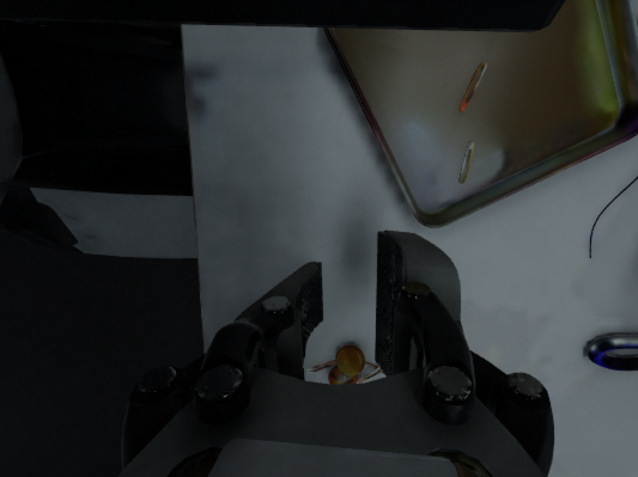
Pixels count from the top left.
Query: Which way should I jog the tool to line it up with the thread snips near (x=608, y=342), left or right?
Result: With respect to the fingers, the thread snips near (x=608, y=342) is located on the right.
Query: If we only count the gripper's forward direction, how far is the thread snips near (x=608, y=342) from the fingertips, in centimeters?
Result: Counting only the direction the gripper points, the thread snips near (x=608, y=342) is ahead of the jaw tips by 3.4 cm.
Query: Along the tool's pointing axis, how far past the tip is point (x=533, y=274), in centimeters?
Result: In the pointing direction, the distance still to close between the jaws and point (x=533, y=274) is 4.3 cm.
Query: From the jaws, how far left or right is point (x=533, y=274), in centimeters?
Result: With respect to the gripper tips, the lateral displacement of point (x=533, y=274) is 10.7 cm to the right.
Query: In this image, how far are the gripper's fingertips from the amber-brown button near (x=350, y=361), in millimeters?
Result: The straight-line distance between the gripper tips and the amber-brown button near (x=350, y=361) is 89 mm.
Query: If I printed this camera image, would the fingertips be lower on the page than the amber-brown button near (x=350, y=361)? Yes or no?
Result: No.
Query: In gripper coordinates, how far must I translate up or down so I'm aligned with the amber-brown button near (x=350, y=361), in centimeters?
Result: The gripper's vertical error to the amber-brown button near (x=350, y=361), expressed in its own frame, is 8.3 cm down.
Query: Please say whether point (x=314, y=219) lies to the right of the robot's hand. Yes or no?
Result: No.
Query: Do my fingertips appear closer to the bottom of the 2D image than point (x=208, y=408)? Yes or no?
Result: No.
